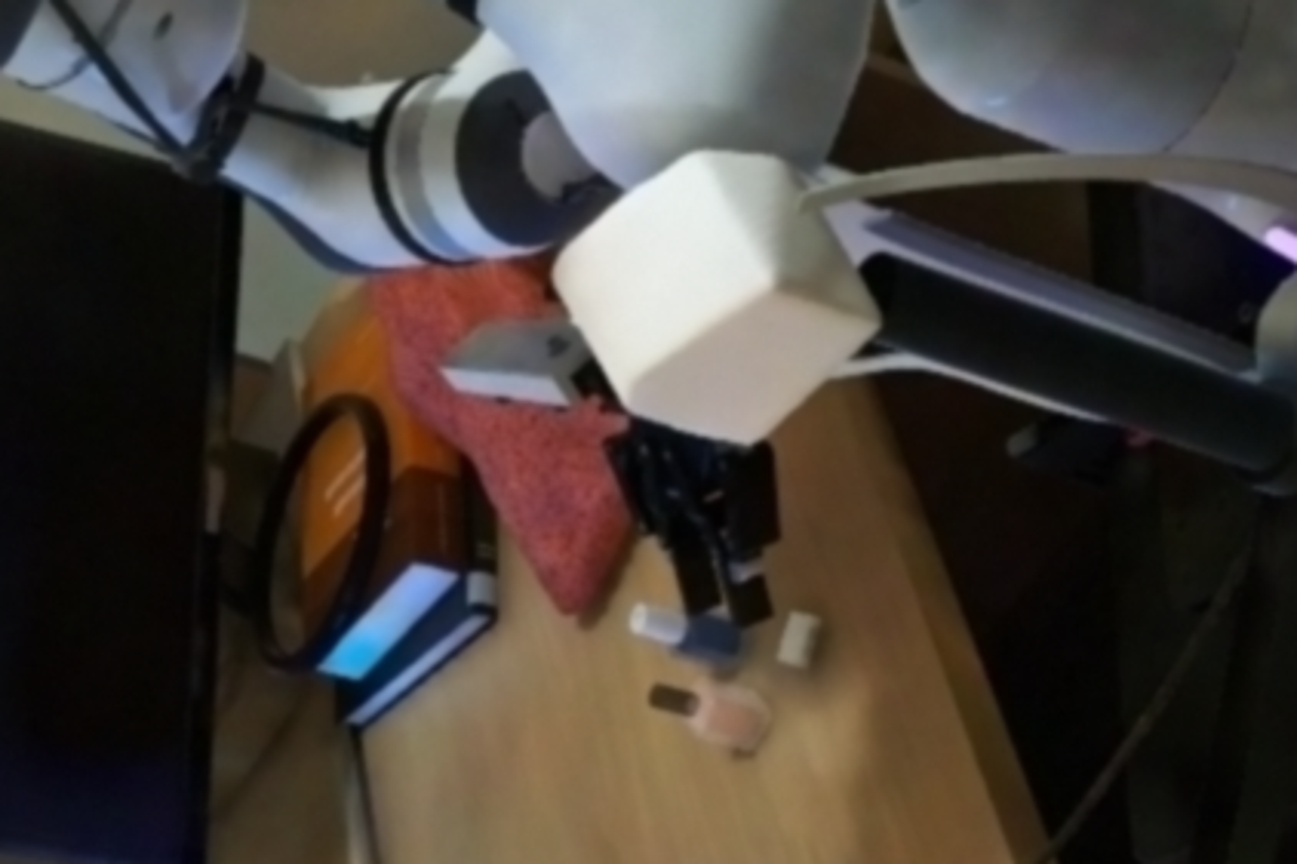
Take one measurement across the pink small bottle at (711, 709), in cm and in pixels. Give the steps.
Real span ≈ 7.0 cm
Edge pixels: (649, 693), (767, 725)
Span in the image = sqrt((767 - 649)^2 + (725 - 693)^2) = 122 px
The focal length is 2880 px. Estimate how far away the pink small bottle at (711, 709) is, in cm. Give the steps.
Depth = focal length * real span / span in the image = 2880 * 7.0 / 122 = 165.2 cm
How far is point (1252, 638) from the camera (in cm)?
101.2
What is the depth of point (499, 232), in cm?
140.9
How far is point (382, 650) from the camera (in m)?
1.988
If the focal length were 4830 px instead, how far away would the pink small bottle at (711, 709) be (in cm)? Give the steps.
Depth = focal length * real span / span in the image = 4830 * 7.0 / 122 = 277.1 cm
